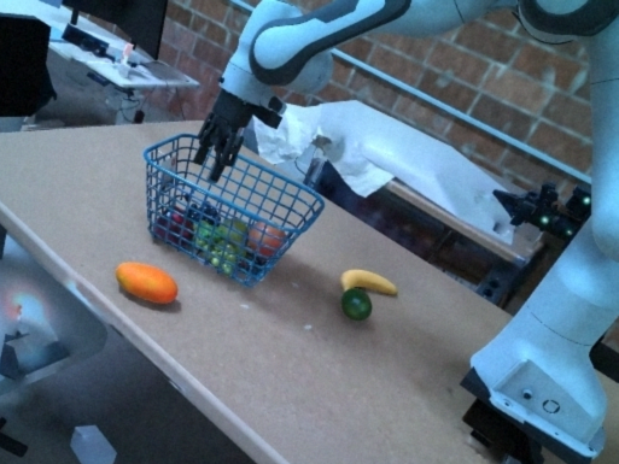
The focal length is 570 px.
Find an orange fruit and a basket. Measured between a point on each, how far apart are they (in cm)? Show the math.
Orange fruit: pixel (152, 277), depth ≈ 95.6 cm
Basket: pixel (165, 171), depth ≈ 102.8 cm
Offset across the image ≈ 18.8 cm
Depth offset = 102.8 − 95.6 = 7.2 cm
Distance = √(offset across the image² + depth offset²) = √(18.8² + 7.2²) = 20.1 cm
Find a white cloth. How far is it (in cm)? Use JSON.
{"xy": [421, 164], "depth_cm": 236.8}
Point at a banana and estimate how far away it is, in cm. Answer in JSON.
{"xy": [371, 279], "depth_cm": 127.2}
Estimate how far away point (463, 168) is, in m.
2.55
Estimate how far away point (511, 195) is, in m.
1.42
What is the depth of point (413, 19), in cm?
83.7
